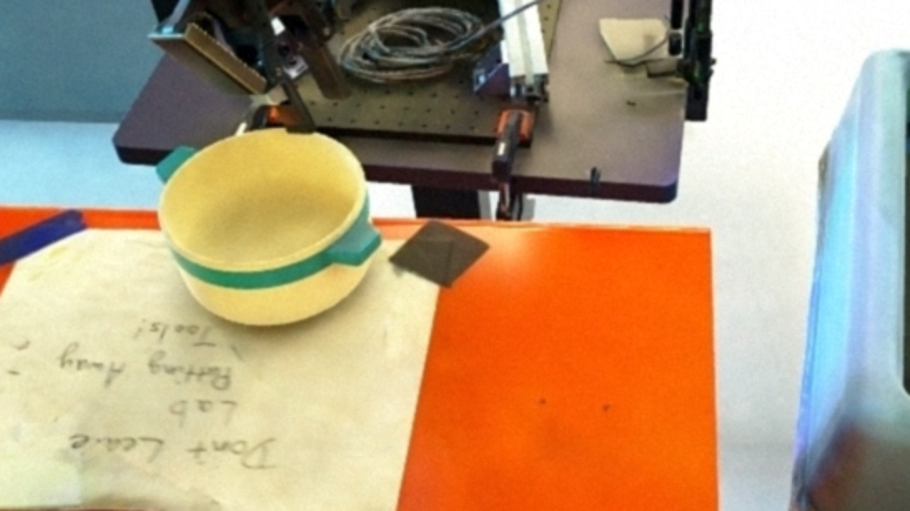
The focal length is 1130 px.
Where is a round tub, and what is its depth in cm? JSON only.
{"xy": [273, 220], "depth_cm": 75.7}
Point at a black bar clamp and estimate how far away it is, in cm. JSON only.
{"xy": [503, 158], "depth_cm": 109.9}
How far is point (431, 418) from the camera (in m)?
0.653
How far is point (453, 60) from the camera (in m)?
1.229
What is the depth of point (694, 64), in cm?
119.2
